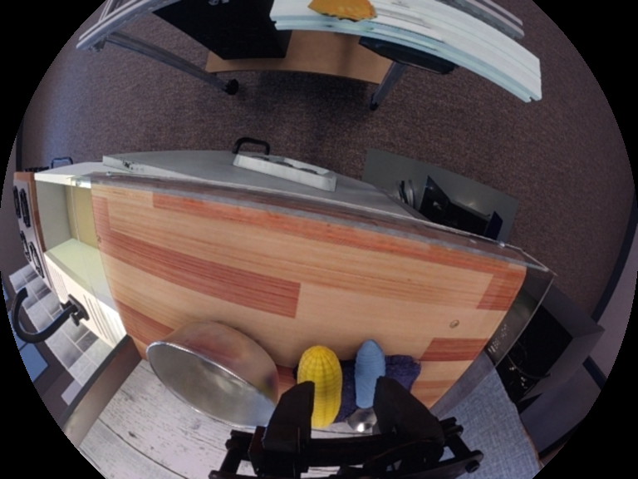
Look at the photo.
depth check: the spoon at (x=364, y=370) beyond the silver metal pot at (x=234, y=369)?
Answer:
yep
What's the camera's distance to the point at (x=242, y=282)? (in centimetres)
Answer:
13.8 cm
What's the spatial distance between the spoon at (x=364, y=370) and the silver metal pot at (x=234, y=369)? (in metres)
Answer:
0.088 m
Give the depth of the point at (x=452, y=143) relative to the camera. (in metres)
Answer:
0.539 m
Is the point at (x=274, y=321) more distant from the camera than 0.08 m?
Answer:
yep
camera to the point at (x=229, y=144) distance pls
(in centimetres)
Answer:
60.2 cm
